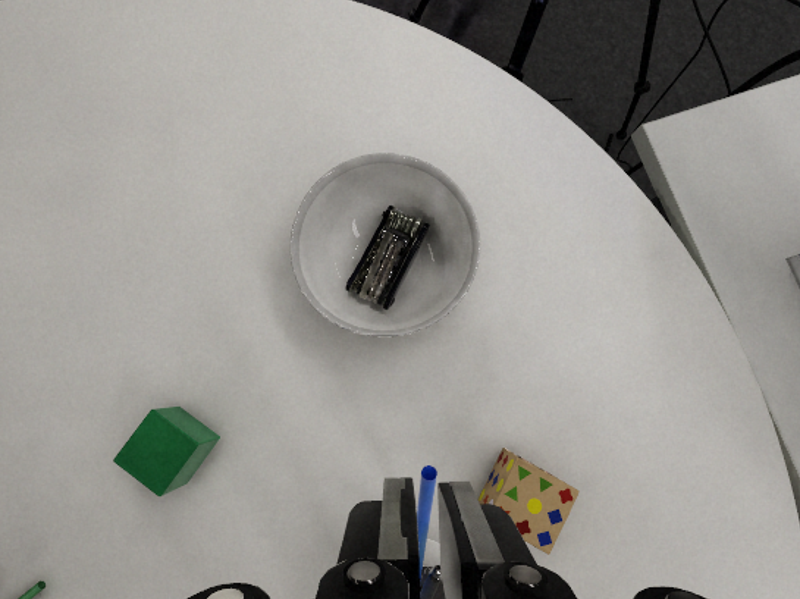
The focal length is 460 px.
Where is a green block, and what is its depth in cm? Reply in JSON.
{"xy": [187, 439], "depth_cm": 37.4}
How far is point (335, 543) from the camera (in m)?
0.406
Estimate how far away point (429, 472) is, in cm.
22.5
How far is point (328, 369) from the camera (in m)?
0.432
